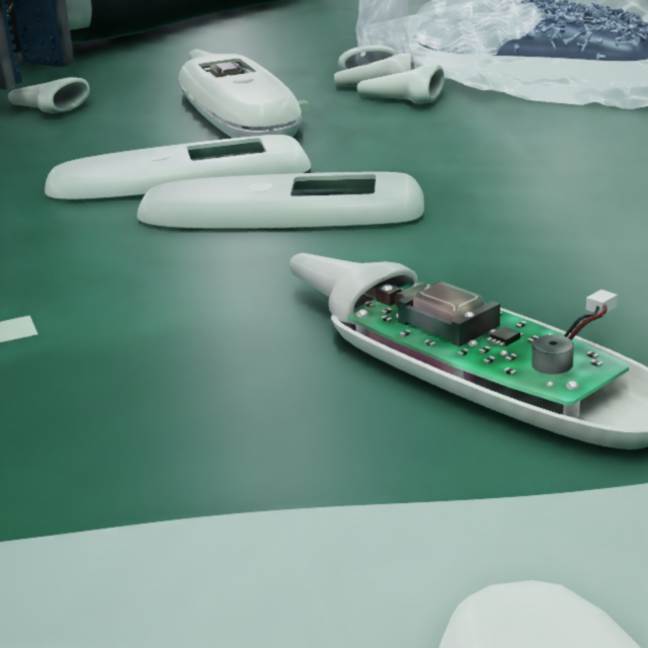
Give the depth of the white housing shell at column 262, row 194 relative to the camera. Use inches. 15.4 inches.
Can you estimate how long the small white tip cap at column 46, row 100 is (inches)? 1.3 inches.
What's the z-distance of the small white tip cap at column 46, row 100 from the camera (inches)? 20.0 inches.
